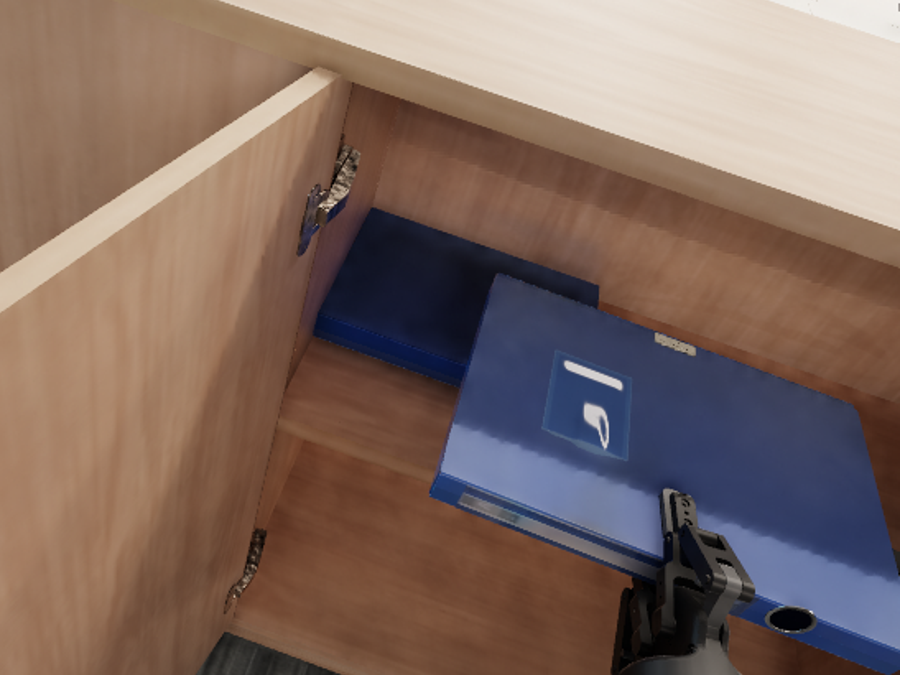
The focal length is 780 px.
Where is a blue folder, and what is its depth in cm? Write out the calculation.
Pixel: (760, 448)
Edge pixels: (461, 382), (891, 548)
Size in pixels = √((891 - 461)² + (548 - 382)²) = 461 px
Actual size ≈ 32.2 cm
Distance = focal length × actual size / size in pixels = 780 × 32.2 / 461 = 54.5 cm
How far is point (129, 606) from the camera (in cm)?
62.0
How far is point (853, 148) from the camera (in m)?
0.556
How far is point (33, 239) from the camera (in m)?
0.682
